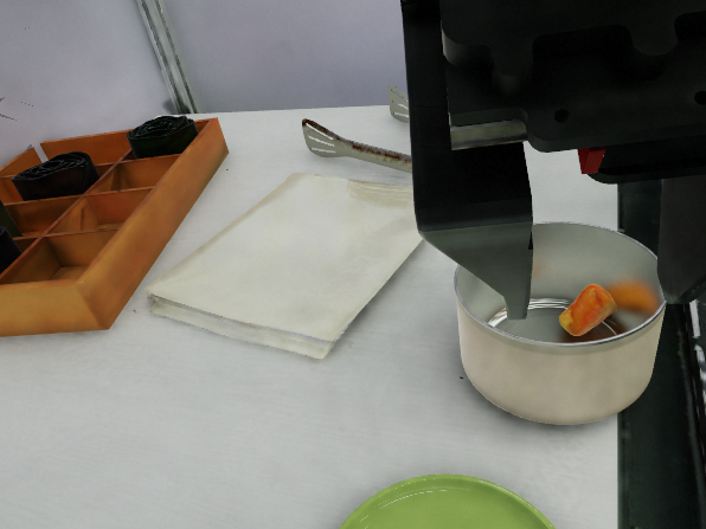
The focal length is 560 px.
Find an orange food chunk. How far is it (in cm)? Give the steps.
Position in the image: (596, 308)
Edges: (568, 331), (607, 292)
Apparent span = √((607 - 568)² + (331 - 292)²) = 55 px
Actual span ≈ 3.3 cm
Depth = focal length × actual span / apparent span = 560 × 3.3 / 55 = 33.6 cm
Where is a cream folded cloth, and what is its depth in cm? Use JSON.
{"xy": [305, 257], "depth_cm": 47.8}
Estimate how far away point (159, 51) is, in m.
0.906
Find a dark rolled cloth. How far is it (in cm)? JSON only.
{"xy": [161, 139], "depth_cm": 64.2}
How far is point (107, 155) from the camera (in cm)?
74.6
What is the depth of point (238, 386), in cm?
38.2
